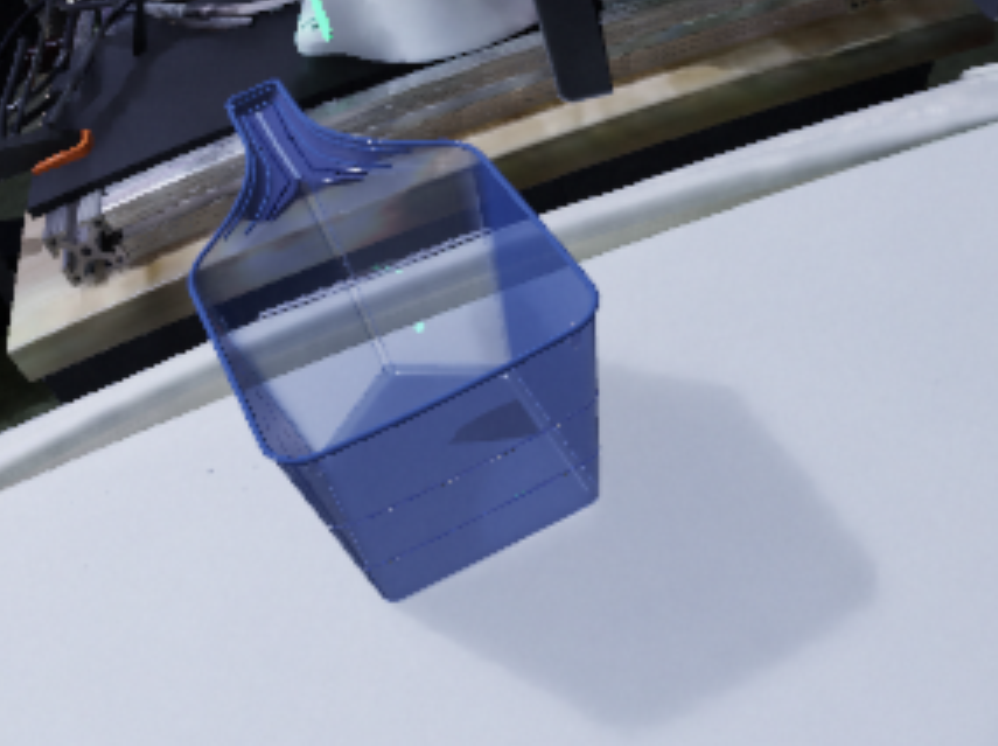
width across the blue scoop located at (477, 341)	0.066 m
